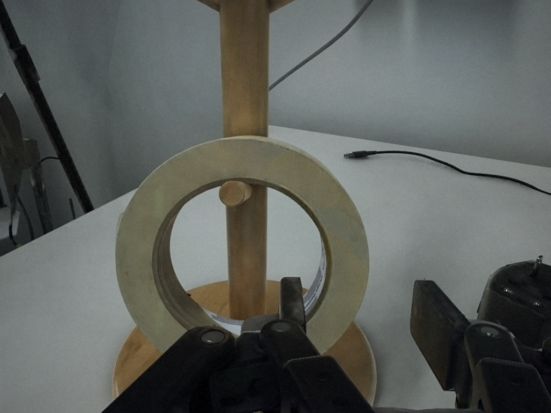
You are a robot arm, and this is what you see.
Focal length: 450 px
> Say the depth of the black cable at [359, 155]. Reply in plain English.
The z-distance from the camera to the black cable at [359, 155] is 26.0 inches.
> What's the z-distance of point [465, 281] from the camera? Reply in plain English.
Along the camera's viewing axis, point [465, 281] is 15.2 inches out.
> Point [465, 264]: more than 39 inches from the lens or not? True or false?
False
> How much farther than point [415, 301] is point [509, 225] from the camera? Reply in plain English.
Point [509, 225] is farther from the camera than point [415, 301] by 12.5 inches.
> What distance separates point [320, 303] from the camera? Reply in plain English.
Point [320, 303] sits 8.2 inches from the camera.
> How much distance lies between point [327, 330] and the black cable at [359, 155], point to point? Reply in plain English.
The direct distance between point [327, 330] and the black cable at [359, 155] works out to 18.8 inches.
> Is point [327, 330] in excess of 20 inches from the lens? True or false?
False
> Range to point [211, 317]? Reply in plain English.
The estimated depth of point [211, 317] from the camera is 9.1 inches.
